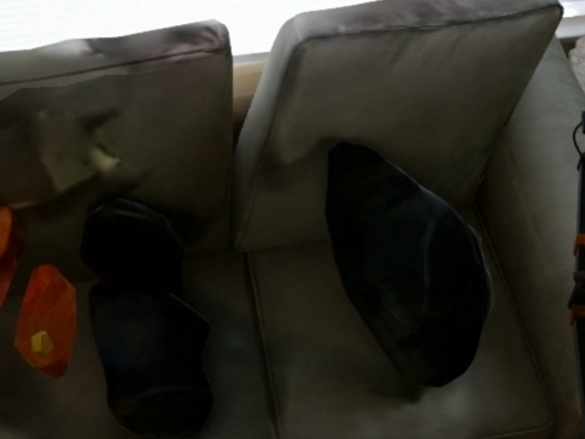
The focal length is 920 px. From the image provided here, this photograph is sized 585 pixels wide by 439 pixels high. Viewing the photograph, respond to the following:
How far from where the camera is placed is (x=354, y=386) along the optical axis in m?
1.70

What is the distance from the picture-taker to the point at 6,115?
5.328 ft

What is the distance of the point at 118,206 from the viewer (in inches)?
67.04

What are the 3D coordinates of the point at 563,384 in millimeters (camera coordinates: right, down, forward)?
(476, 288, 1591)

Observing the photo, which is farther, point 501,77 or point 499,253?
point 499,253

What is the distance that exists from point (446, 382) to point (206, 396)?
43.4 cm

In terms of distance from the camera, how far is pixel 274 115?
1728mm

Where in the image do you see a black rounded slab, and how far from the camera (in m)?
(173, 398), 1.629 m

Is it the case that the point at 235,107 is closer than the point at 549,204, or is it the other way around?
the point at 549,204

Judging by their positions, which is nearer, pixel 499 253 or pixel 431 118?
pixel 431 118

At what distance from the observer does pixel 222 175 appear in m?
1.79

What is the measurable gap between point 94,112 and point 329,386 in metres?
0.66

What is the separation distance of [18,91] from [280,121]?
0.47 m

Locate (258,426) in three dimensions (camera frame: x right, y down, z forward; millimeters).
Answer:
(-62, 378, 1673)

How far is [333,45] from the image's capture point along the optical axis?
65.79 inches

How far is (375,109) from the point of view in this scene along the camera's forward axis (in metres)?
1.72

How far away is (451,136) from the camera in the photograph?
5.828 feet

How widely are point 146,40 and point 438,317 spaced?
0.74 m

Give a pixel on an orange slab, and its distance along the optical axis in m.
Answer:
(53,323), 1.618 m
